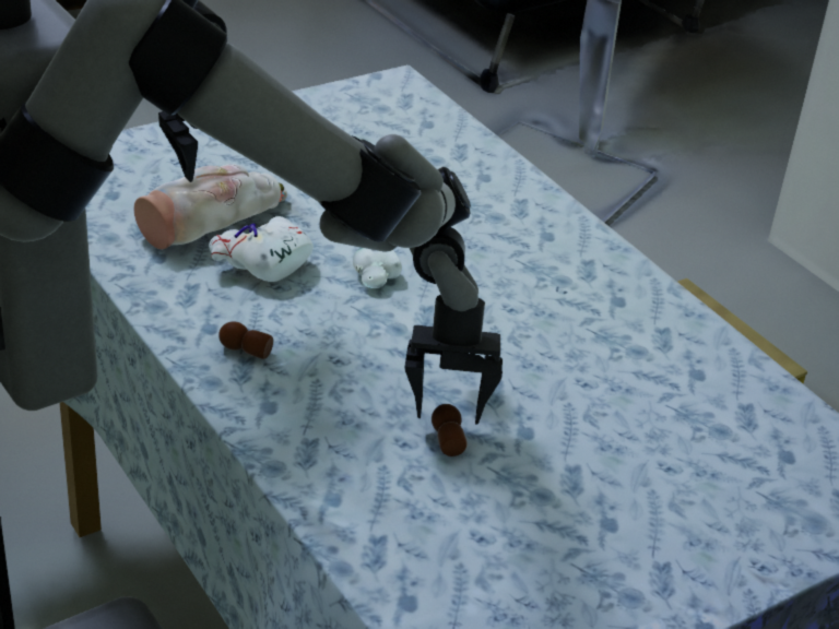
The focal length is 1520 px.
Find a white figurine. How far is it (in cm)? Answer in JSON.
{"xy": [268, 244], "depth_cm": 198.4}
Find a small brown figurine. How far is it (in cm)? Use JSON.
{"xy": [449, 417], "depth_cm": 176.6}
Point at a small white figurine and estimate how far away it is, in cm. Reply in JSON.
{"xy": [383, 268], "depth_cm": 200.9}
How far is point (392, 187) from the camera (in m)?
1.38
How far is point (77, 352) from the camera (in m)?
1.57
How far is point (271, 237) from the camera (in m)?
1.99
